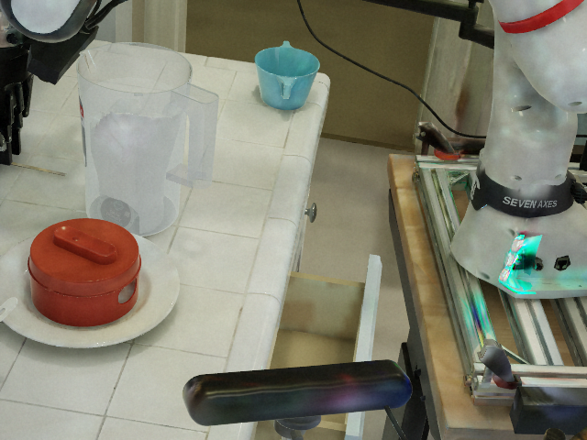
Which is nearest the camera out of the clear jug at pixel (133, 183) and the point at (393, 169)? the clear jug at pixel (133, 183)
Which is nearest the camera out of the red round container at pixel (105, 258) and the blue cup at pixel (297, 68)? the red round container
Which is nearest the camera out of the point at (351, 200) and the point at (581, 351)? the point at (581, 351)
Which is nearest the camera out of the point at (54, 348) and the point at (456, 339)? the point at (54, 348)
